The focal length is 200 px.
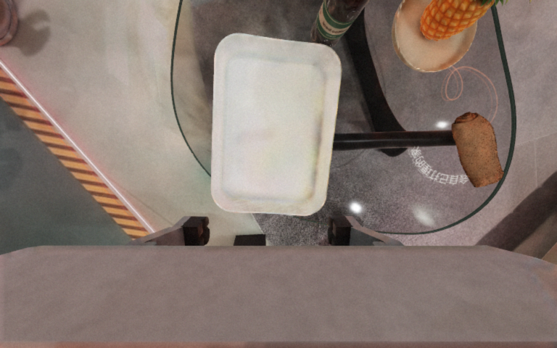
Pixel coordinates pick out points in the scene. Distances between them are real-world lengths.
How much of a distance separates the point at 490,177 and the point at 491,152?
0.203ft

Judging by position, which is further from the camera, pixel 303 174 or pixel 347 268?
pixel 303 174

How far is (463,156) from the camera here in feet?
1.659

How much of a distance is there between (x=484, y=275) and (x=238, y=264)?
0.253ft

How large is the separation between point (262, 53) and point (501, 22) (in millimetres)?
1152

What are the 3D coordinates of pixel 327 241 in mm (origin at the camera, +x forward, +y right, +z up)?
(972, 240, -329)

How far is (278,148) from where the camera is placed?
488 millimetres

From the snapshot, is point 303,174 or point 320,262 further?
point 303,174

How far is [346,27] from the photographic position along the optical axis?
35.6 cm

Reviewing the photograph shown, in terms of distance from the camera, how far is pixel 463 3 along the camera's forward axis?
1.188 feet

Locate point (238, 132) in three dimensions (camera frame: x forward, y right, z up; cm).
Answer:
(47.4, -9.6, 10.0)

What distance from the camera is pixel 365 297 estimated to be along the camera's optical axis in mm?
54

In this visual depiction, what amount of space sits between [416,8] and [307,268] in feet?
2.114

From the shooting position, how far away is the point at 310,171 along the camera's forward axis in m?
0.504

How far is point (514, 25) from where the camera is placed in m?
0.861

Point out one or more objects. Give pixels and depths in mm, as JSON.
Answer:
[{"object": "brown cloth", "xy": [486, 164], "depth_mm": 497}, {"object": "white container", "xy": [296, 114], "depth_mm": 477}]

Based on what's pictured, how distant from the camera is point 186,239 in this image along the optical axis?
0.113 meters

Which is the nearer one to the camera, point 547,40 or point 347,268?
point 347,268
